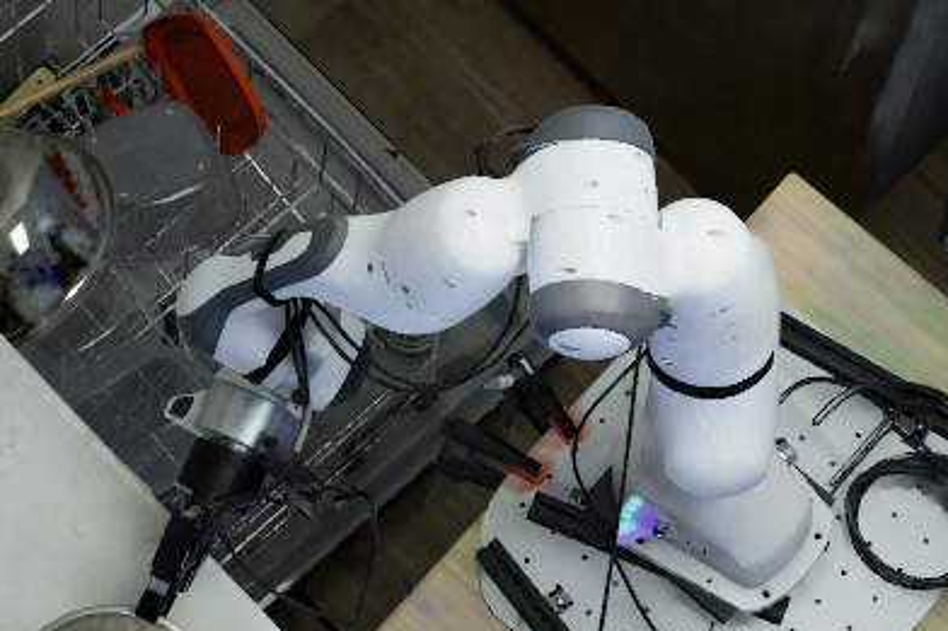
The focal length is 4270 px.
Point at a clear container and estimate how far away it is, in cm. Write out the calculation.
Position in the image: (165, 175)
Endpoints: (114, 195), (229, 164)
Size in the image = sqrt((229 - 114)**2 + (195 - 164)**2) = 119 px
Actual size ~ 12.9 cm
Depth = focal length * actual size / size in the image = 4270 * 12.9 / 119 = 462.9 cm
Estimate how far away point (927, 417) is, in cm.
424.7
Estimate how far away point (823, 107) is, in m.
4.689
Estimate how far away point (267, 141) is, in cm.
497.6
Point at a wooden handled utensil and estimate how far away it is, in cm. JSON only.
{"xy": [97, 68], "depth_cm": 454.5}
